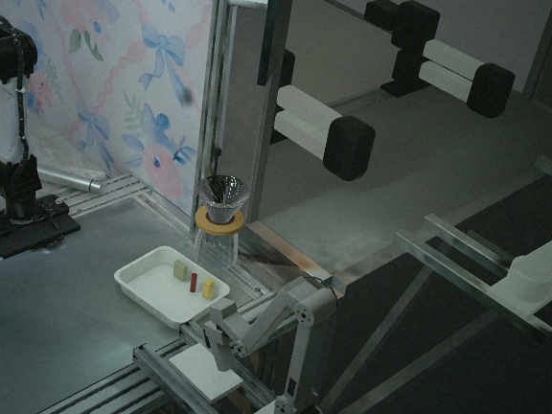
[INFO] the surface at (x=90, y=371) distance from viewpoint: 1.46 meters
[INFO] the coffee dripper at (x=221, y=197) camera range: 1.70 meters
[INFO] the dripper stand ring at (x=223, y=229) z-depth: 1.67 meters
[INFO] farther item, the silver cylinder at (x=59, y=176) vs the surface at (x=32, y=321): The silver cylinder at (x=59, y=176)
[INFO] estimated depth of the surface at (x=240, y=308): 1.65 meters
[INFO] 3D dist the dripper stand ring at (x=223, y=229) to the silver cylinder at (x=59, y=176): 0.46 meters
